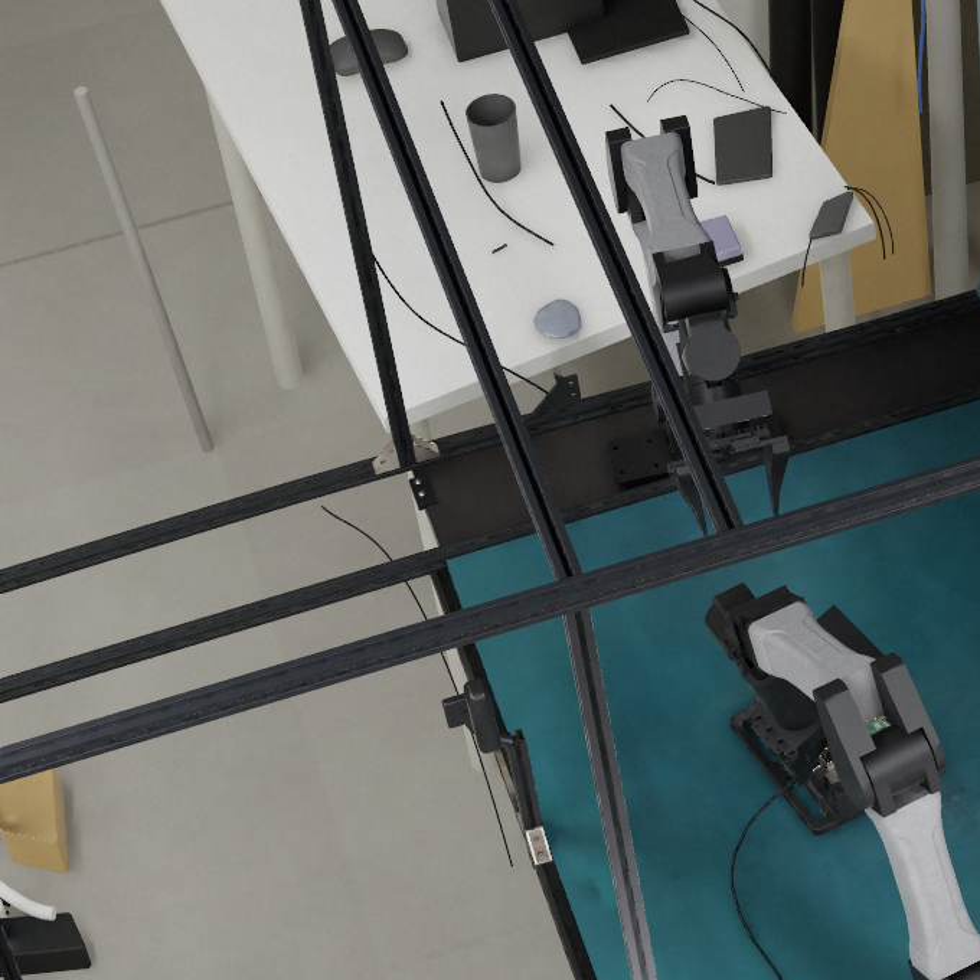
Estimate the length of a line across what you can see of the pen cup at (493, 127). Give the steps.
True size ≈ 11.1 cm
Edges: (488, 93), (501, 182)
Apparent size = √((501 - 488)² + (182 - 93)²) = 90 px
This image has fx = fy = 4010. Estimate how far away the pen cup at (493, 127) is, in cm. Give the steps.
Distance from the camera = focal length × true size / apparent size = 4010 × 11.1 / 90 = 494.6 cm
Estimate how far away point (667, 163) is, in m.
4.28
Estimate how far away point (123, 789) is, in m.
5.36
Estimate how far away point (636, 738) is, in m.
4.36
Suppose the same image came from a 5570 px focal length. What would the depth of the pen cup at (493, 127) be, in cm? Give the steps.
Distance from the camera = focal length × true size / apparent size = 5570 × 11.1 / 90 = 687.0 cm
